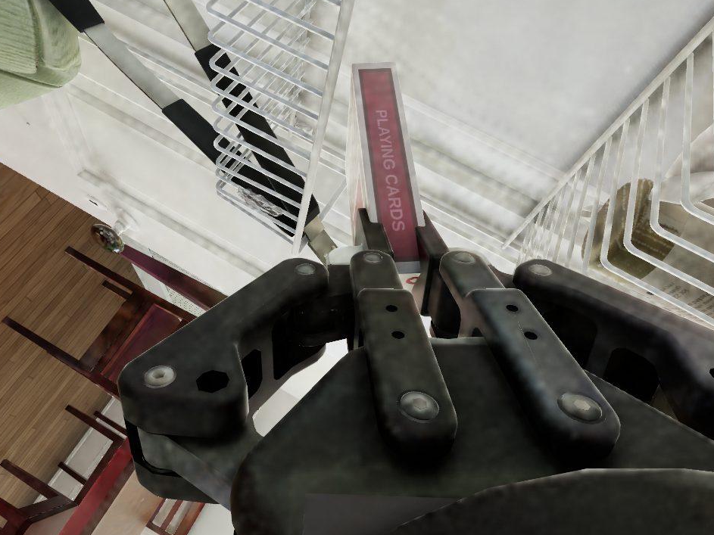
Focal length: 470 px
1. What depth does the camera see the chair at <132, 331> at (millimetres)? Just the number.
1822
2. Tell me how far into the scene pixel <133, 398> sits, measured from the camera. Give it in millimetres. Just the number.
78
3. Pixel <195, 65> is how far from the camera (millimetres)? Just the number.
381
